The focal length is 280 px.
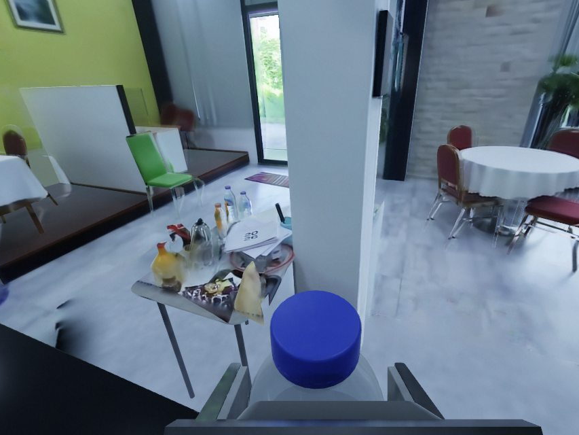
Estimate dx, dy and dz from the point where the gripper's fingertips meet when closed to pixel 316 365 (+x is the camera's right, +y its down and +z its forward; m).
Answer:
(-0.004, -0.029, -0.036)

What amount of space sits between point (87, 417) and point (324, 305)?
0.341 m

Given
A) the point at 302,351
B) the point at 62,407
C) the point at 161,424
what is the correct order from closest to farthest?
the point at 302,351
the point at 161,424
the point at 62,407

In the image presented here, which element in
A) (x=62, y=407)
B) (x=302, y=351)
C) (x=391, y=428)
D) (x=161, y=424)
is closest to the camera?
(x=391, y=428)

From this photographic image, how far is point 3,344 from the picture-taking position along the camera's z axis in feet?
1.300

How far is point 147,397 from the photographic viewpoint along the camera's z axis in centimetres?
31.0

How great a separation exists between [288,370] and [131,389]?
0.326 m

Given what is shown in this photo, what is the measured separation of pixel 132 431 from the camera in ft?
0.920

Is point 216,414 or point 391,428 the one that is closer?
point 391,428

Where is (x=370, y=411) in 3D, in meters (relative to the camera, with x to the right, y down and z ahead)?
(0.009, 0.022, 0.029)

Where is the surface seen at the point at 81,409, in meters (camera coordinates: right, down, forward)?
(-0.212, 0.206, 0.305)

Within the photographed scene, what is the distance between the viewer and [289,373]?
0.085 m

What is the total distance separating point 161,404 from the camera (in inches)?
11.86

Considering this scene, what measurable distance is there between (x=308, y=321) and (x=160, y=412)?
0.297 m

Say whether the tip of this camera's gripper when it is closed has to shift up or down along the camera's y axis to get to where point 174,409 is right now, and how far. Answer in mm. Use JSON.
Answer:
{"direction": "down", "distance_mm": 131}

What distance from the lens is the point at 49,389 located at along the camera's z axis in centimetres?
33.1

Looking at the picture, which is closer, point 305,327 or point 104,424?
point 305,327

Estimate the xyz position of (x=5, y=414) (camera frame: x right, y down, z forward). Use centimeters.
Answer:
(-28.9, 20.9, 30.9)

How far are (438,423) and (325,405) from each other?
0.016 metres

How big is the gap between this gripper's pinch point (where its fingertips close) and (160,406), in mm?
267

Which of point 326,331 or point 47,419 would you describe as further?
point 47,419

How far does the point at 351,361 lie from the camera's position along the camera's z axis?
0.084 meters

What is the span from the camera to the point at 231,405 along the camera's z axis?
9.4 cm

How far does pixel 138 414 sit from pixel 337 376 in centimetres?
31.1

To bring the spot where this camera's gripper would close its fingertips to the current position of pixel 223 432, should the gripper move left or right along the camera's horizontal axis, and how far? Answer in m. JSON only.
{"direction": "left", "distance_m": 0.017}

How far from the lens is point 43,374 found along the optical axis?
348 mm

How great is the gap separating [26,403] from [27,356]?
3.02 inches
